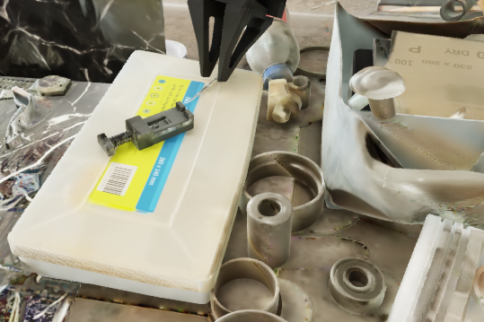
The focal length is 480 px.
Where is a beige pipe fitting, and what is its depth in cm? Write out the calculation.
Position in the image: (281, 111)
Opposite edges: (267, 100), (300, 100)
Size in the image = 300 - 267 = 33 px
Actual size ~ 3.5 cm
Distance = focal length * actual size / size in the image = 480 * 3.5 / 33 = 50.9 cm
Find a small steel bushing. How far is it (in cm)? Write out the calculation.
Position in the image: (272, 213)
Opposite edges: (247, 230), (291, 230)
Size in the image = 291 - 247 = 44 px
Actual size ~ 3.3 cm
Distance = focal length * actual size / size in the image = 480 * 3.3 / 44 = 36.0 cm
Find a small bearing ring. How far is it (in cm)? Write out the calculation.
Position in the image: (347, 268)
Opposite edges: (348, 310), (365, 259)
Size in the image = sqrt((365 - 348)**2 + (310 - 259)**2) = 54 px
Actual size ~ 4.0 cm
Distance = focal length * actual size / size in the image = 480 * 4.0 / 54 = 35.6 cm
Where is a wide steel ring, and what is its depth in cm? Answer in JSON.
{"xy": [293, 167], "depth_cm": 43.8}
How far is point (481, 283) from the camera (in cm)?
25.1
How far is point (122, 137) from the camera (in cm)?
39.9
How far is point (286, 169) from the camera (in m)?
0.443
